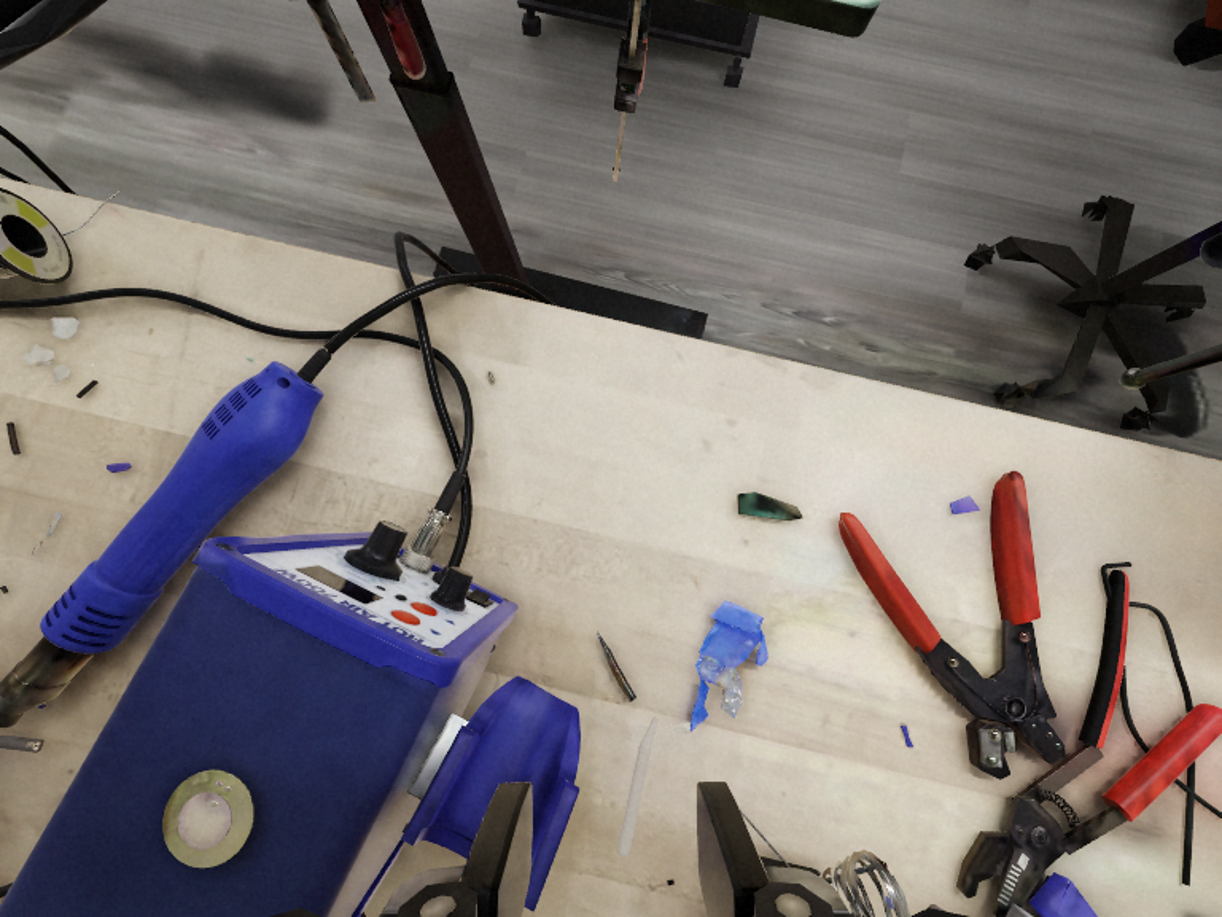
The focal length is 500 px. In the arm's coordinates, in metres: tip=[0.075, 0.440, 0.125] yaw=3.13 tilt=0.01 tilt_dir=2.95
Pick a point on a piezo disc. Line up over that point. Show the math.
Piezo disc: pixel (196, 838)
Going straight down, the gripper lands at: (608, 644)
Gap right in the image ≈ -0.126 m
Gap up in the image ≈ -0.024 m
Image right, in the arm's axes = (cos(yaw), sin(yaw)) = (cos(3.13), sin(3.13)) = (-1.000, 0.012)
Image up, in the arm's axes = (-sin(yaw), cos(yaw)) = (-0.012, -1.000)
Move = gap right * image right + gap up * image up = -0.126 * (-1.000, 0.012) + (-0.024) * (-0.012, -1.000) = (0.126, 0.022) m
Goal = tip + move = (0.075, 0.440) + (0.126, 0.022) = (0.201, 0.462) m
Distance to move = sqrt(0.126^2 + 0.022^2) = 0.128 m
Lined up already (within 0.02 m)? 0.128 >= 0.02, so no
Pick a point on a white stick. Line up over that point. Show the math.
White stick: pixel (642, 752)
Going straight down, the gripper lands at: (608, 644)
Gap right in the image ≈ 0.020 m
Gap up in the image ≈ -0.057 m
Image right, in the arm's axes = (cos(yaw), sin(yaw)) = (cos(3.13), sin(3.13)) = (-1.000, 0.012)
Image up, in the arm's axes = (-sin(yaw), cos(yaw)) = (-0.012, -1.000)
Move = gap right * image right + gap up * image up = 0.020 * (-1.000, 0.012) + (-0.057) * (-0.012, -1.000) = (-0.019, 0.057) m
Goal = tip + move = (0.075, 0.440) + (-0.019, 0.057) = (0.056, 0.497) m
Distance to move = sqrt((-0.019)^2 + 0.057^2) = 0.060 m
Lined up already (within 0.02 m)? 0.060 >= 0.02, so no
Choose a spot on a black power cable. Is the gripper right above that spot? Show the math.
Black power cable: pixel (357, 327)
Going straight down, the gripper lands at: (608, 644)
Gap right in the image ≈ -0.145 m
Gap up in the image ≈ 0.184 m
Image right, in the arm's axes = (cos(yaw), sin(yaw)) = (cos(3.13), sin(3.13)) = (-1.000, 0.012)
Image up, in the arm's axes = (-sin(yaw), cos(yaw)) = (-0.012, -1.000)
Move = gap right * image right + gap up * image up = -0.145 * (-1.000, 0.012) + 0.184 * (-0.012, -1.000) = (0.143, -0.186) m
Goal = tip + move = (0.075, 0.440) + (0.143, -0.186) = (0.218, 0.254) m
Distance to move = sqrt(0.143^2 + (-0.186)^2) = 0.235 m
Lined up (within 0.02 m)? 0.235 >= 0.02, so no
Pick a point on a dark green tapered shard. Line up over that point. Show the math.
Dark green tapered shard: pixel (758, 505)
Going straight down, the gripper lands at: (608, 644)
Gap right in the image ≈ 0.092 m
Gap up in the image ≈ 0.082 m
Image right, in the arm's axes = (cos(yaw), sin(yaw)) = (cos(3.13), sin(3.13)) = (-1.000, 0.012)
Image up, in the arm's axes = (-sin(yaw), cos(yaw)) = (-0.012, -1.000)
Move = gap right * image right + gap up * image up = 0.092 * (-1.000, 0.012) + 0.082 * (-0.012, -1.000) = (-0.093, -0.081) m
Goal = tip + move = (0.075, 0.440) + (-0.093, -0.081) = (-0.018, 0.359) m
Distance to move = sqrt((-0.093)^2 + (-0.081)^2) = 0.123 m
Lined up already (within 0.02 m)? 0.123 >= 0.02, so no
